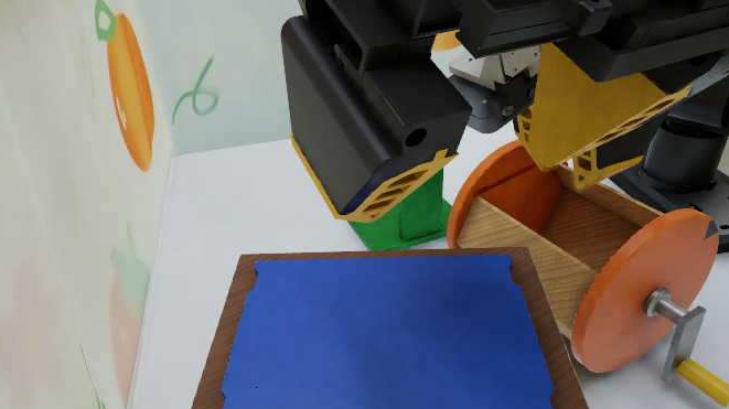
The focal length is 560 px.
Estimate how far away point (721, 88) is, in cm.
46.7
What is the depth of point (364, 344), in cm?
23.9
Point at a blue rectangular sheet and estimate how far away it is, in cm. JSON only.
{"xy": [429, 321], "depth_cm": 24.7}
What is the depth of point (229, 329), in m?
0.258
